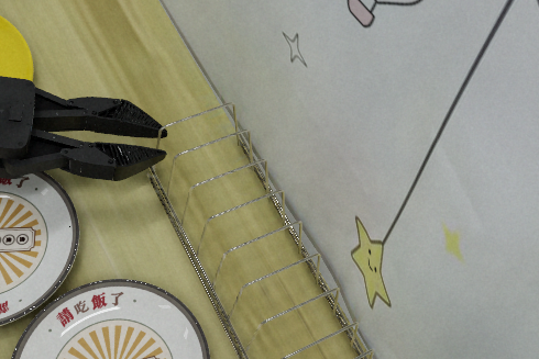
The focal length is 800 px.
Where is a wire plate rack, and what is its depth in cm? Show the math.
Pixel: (242, 144)
Opposite edges: (201, 285), (301, 235)
Size in the image = sqrt((301 - 201)**2 + (285 - 235)**2) = 112 px
True size ~ 11.2 cm
Distance from the camera = focal length * true size / size in the image = 800 * 11.2 / 112 = 80.0 cm
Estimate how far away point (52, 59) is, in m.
0.901
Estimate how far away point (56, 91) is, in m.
0.881
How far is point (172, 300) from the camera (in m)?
0.770
